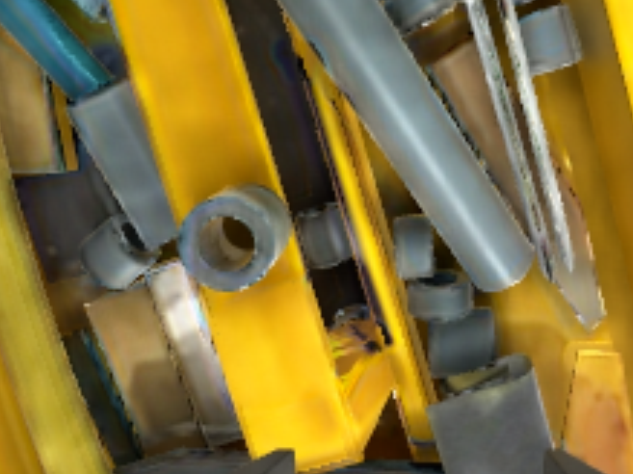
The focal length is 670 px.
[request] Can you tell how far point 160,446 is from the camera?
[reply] Roughly 233 millimetres.
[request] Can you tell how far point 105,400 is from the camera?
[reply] Roughly 233 millimetres.
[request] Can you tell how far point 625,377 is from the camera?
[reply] Roughly 205 millimetres.
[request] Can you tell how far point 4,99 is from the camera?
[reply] Roughly 213 millimetres.
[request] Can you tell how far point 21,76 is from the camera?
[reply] Roughly 210 millimetres.
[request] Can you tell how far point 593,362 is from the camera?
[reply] Roughly 203 millimetres.
